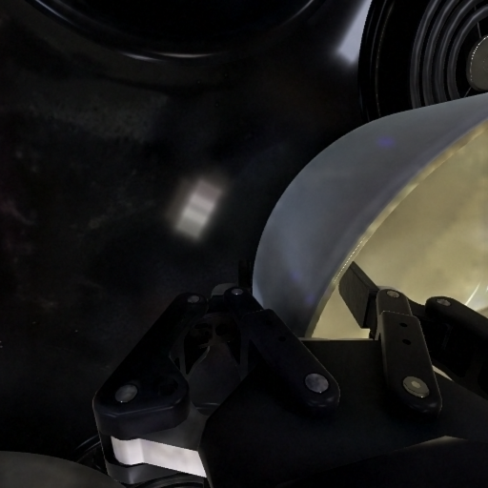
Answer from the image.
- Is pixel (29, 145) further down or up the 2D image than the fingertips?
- Up.
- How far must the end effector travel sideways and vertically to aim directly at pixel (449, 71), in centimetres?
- Right 11.0 centimetres and up 12.0 centimetres.
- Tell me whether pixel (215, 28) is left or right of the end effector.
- Left.
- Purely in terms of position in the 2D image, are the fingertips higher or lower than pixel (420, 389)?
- Higher.
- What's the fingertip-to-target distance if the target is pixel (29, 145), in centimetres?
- Roughly 16.7 centimetres.
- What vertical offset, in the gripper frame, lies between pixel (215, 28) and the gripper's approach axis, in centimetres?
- Up 14.0 centimetres.
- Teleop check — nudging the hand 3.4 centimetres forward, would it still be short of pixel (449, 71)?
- Yep.
